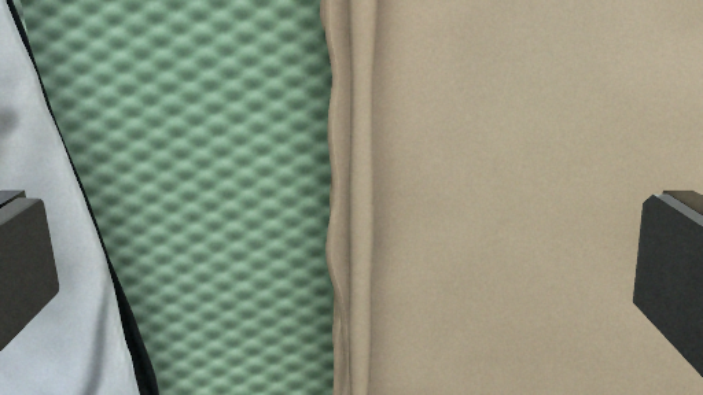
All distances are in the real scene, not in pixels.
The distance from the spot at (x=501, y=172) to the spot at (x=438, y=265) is 3.1cm.
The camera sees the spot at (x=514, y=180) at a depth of 15.6cm.
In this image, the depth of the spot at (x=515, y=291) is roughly 16.0cm.
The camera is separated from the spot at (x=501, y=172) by 15.6cm.
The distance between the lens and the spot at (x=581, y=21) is 15.0cm.
